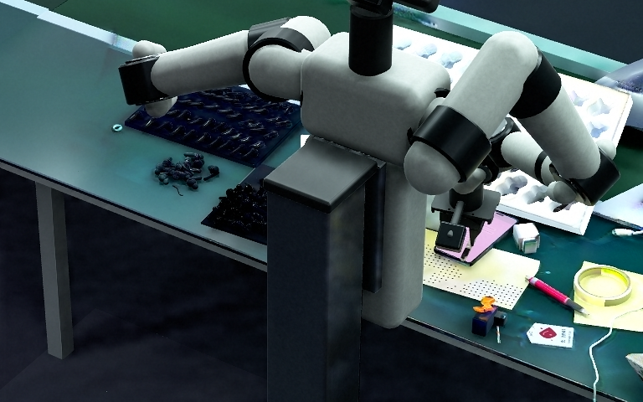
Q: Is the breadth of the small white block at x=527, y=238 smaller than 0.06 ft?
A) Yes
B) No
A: B) No
